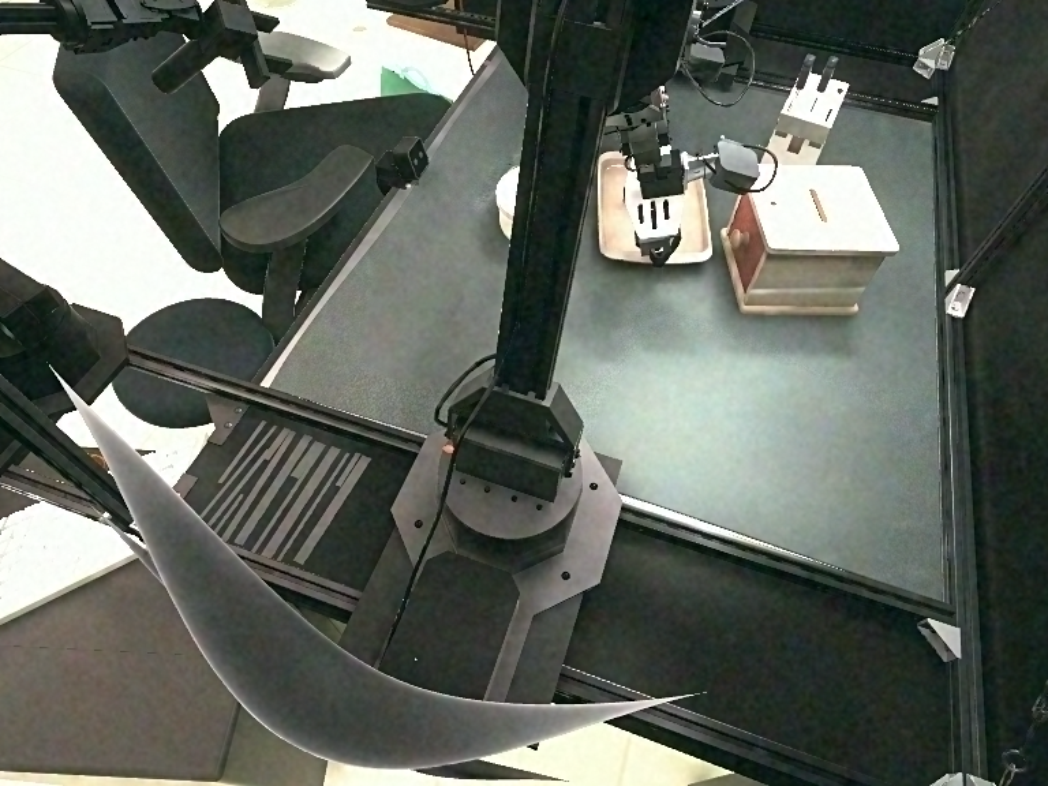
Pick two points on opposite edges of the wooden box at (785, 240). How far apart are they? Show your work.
True span ≈ 21.0 cm
Edges: (722, 240), (896, 240)
Span in the image = 896 - 722 = 174 px
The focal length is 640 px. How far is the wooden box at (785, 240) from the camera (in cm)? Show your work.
Depth = focal length * true span / span in the image = 640 * 21.0 / 174 = 77.2 cm
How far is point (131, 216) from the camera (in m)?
1.982
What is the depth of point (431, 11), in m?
1.182
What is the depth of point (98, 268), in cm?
185.5
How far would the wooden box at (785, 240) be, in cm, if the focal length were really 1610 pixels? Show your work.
Depth = focal length * true span / span in the image = 1610 * 21.0 / 174 = 194.3 cm
